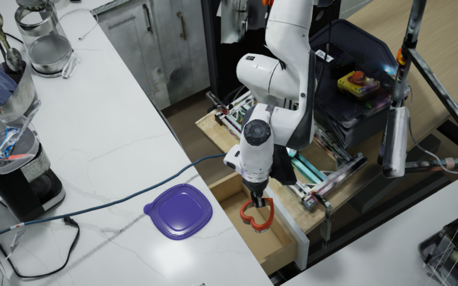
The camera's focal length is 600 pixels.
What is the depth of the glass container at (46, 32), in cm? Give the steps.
Physical size ≈ 13.9 cm
Edge pixels: (22, 40), (62, 27)
Size in the image = sqrt((62 - 22)^2 + (40 - 27)^2) = 42 px
Distance from the camera = focal length * physical size / size in the image = 600 * 13.9 / 42 = 198.6 cm
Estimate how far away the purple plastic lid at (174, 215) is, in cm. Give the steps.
Physical size ≈ 17.4 cm
Edge pixels: (157, 228), (203, 194)
Size in the image = sqrt((203 - 157)^2 + (228 - 194)^2) = 57 px
Distance from the camera = focal length * physical size / size in the image = 600 * 17.4 / 57 = 183.2 cm
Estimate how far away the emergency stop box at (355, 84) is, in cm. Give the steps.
Physical size ≈ 13.4 cm
Edge pixels: (341, 77), (376, 95)
Size in the image = sqrt((376 - 341)^2 + (95 - 77)^2) = 39 px
Distance from the camera = focal length * physical size / size in the image = 600 * 13.4 / 39 = 206.2 cm
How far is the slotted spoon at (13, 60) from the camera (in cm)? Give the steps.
Physical size ≈ 7.8 cm
Edge pixels: (12, 47), (15, 71)
Size in the image = sqrt((15 - 12)^2 + (71 - 47)^2) = 24 px
Distance from the camera = focal length * physical size / size in the image = 600 * 7.8 / 24 = 195.0 cm
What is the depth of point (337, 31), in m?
2.176
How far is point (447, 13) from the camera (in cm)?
245.7
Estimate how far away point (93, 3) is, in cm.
237.2
